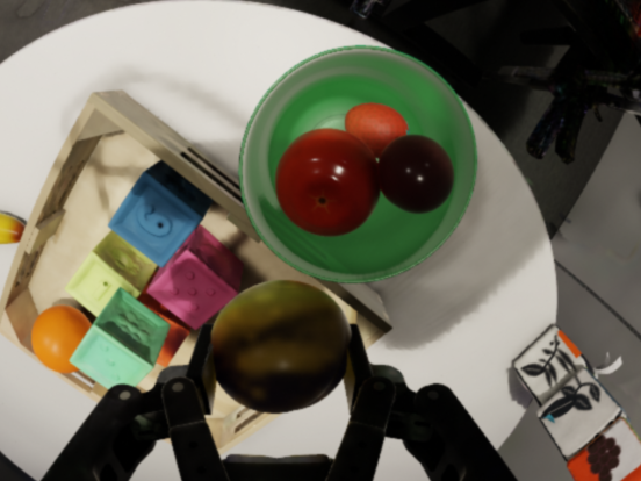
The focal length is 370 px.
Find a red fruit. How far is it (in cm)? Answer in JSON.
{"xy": [326, 184], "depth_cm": 22.1}
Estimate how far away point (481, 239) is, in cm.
32.4
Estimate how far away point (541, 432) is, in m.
0.827
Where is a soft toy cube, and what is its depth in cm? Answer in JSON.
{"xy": [557, 360], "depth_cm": 33.8}
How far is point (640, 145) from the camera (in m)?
0.801
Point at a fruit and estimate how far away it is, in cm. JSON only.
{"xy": [283, 325], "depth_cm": 13.1}
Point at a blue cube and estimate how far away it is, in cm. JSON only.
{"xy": [165, 215], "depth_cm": 25.1}
